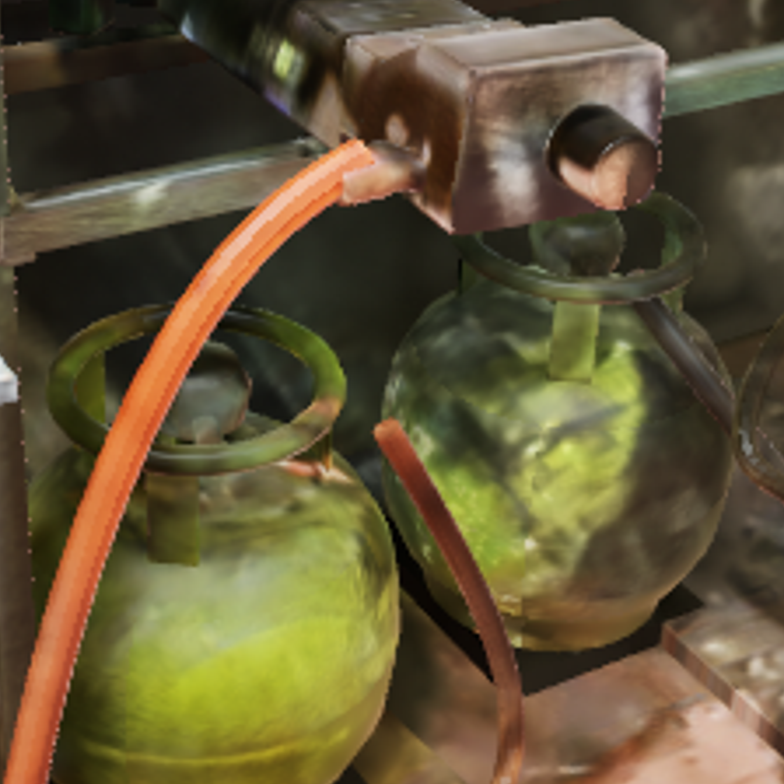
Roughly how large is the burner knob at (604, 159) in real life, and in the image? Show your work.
Physical size ~ 4.4 cm
Opposite edges: (555, 122), (646, 191)
Apparent size = sqrt((646 - 555)**2 + (191 - 122)**2) = 114 px
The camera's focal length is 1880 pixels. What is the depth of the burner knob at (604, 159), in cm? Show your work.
Depth = focal length * physical size / apparent size = 1880 * 4.4 / 114 = 72.6 cm
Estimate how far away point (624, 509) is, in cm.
128.5
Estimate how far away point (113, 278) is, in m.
1.44
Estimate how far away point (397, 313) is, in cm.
160.3
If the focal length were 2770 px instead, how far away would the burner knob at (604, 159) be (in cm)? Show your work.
Depth = focal length * physical size / apparent size = 2770 * 4.4 / 114 = 106.9 cm
